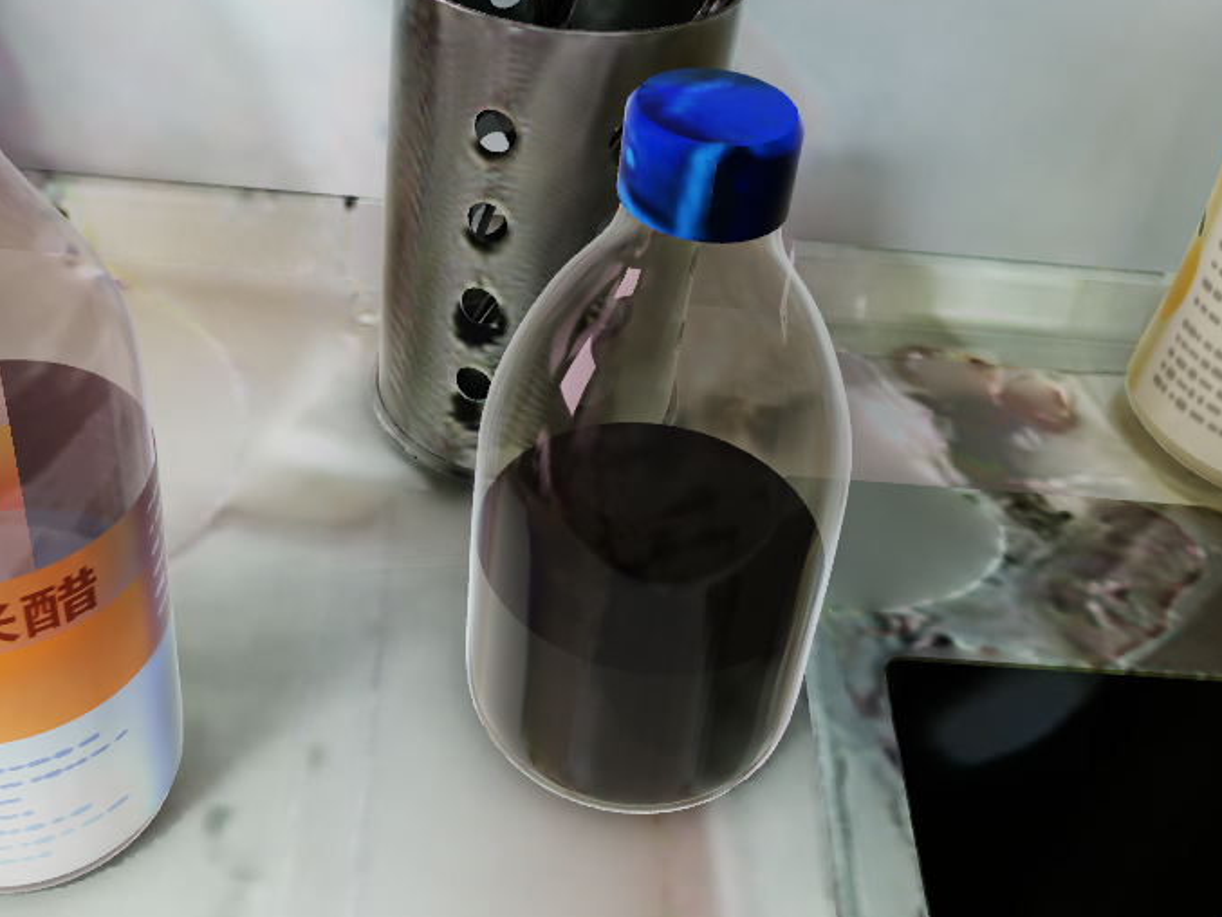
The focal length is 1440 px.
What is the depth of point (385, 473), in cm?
45.3
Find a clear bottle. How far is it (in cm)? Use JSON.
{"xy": [666, 408], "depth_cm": 29.7}
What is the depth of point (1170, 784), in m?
0.44
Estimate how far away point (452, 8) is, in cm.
36.5
